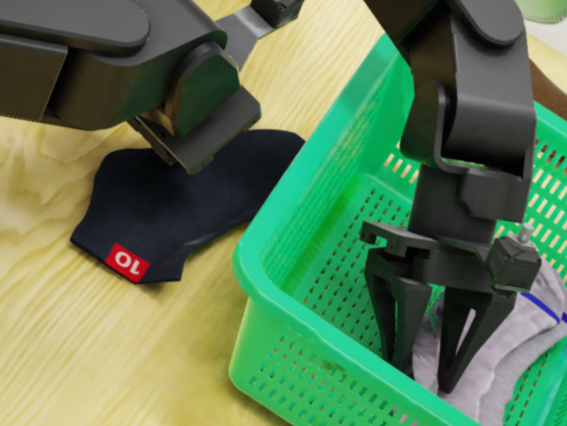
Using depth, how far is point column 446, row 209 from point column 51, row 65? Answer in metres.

0.28

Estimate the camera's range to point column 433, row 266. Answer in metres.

1.43

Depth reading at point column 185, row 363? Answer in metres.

1.43

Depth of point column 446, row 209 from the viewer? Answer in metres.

1.44

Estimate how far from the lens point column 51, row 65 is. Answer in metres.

1.32

